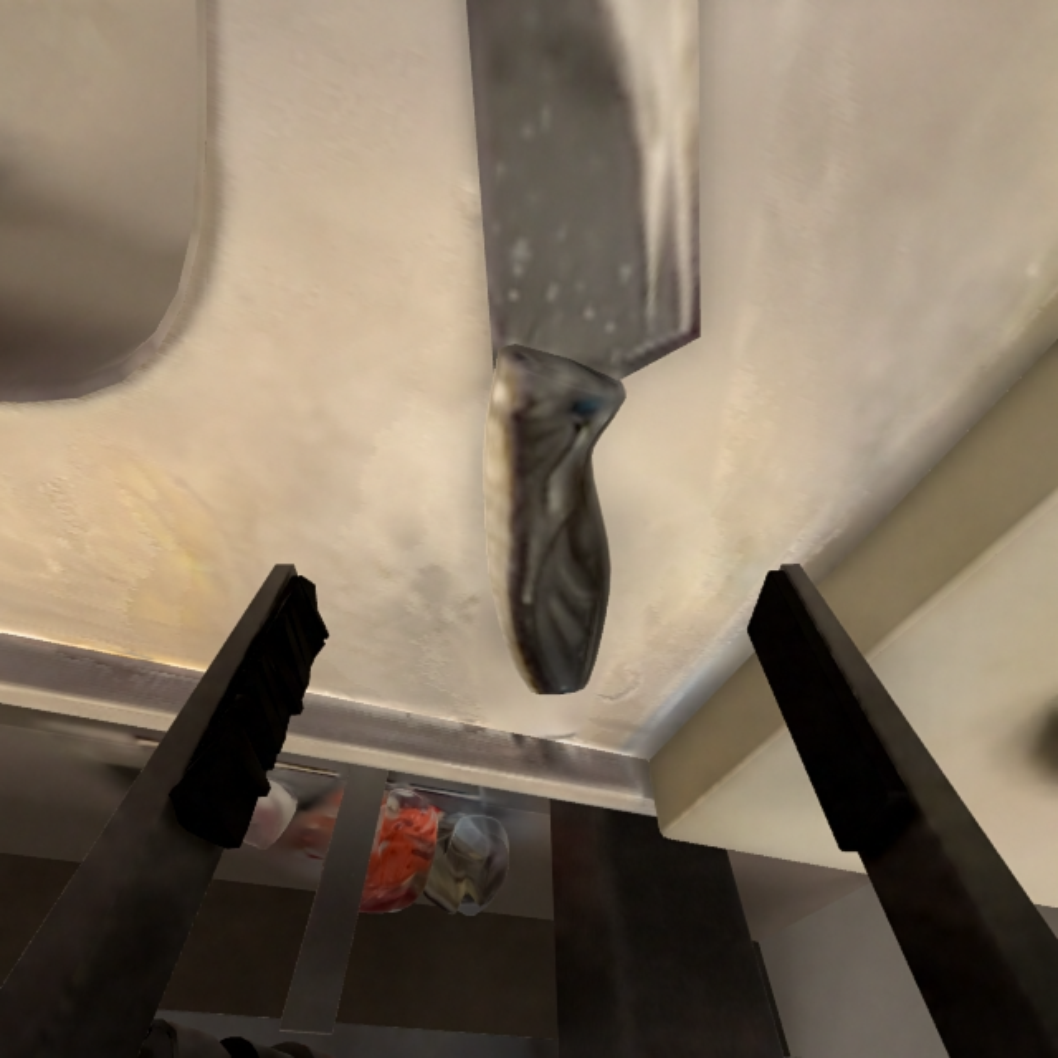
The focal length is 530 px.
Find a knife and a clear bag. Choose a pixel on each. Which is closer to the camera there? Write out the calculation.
Knife: pixel (617, 131), depth ≈ 10.7 cm
Clear bag: pixel (486, 843), depth ≈ 101.2 cm
Depths: 10.7 < 101.2
Answer: knife
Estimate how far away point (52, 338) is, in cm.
17.2
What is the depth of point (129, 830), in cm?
7.0
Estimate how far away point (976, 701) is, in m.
0.18
